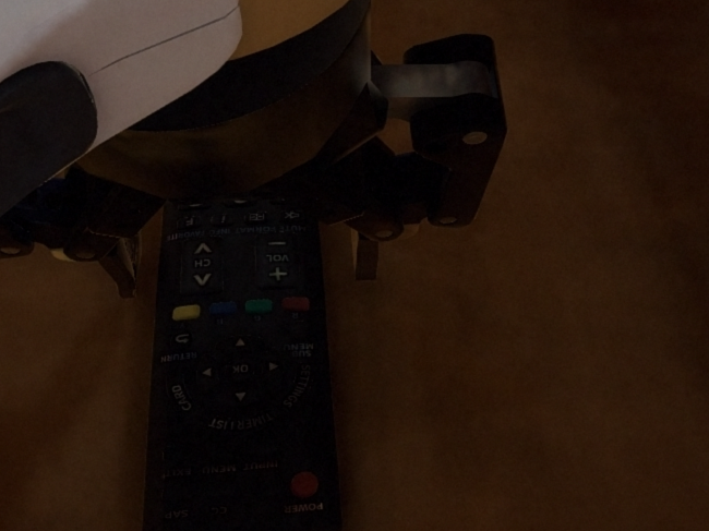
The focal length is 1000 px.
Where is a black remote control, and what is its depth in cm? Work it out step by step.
Pixel: (267, 472)
Opposite edges: (149, 385), (331, 381)
Size in the image = sqrt((331 - 149)^2 + (385 - 381)^2) = 182 px
Physical size ≈ 5.1 cm
Depth = focal length * physical size / size in the image = 1000 * 5.1 / 182 = 28.0 cm
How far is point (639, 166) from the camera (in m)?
0.391
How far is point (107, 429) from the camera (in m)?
0.296
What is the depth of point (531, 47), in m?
0.444
